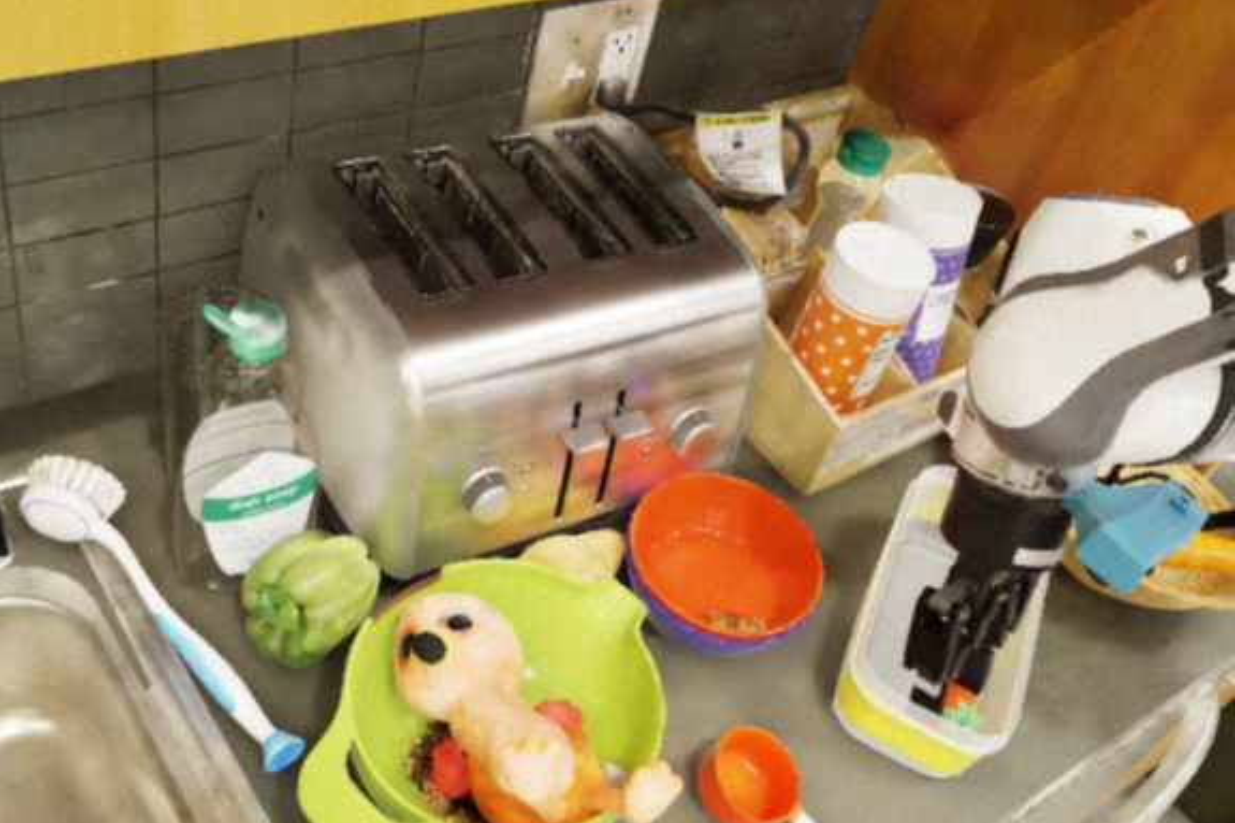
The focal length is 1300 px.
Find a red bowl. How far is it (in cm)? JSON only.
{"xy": [733, 536], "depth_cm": 97.3}
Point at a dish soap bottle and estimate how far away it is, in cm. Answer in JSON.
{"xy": [256, 478], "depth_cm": 78.3}
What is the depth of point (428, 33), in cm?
91.4
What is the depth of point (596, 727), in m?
0.826
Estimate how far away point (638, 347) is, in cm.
84.4
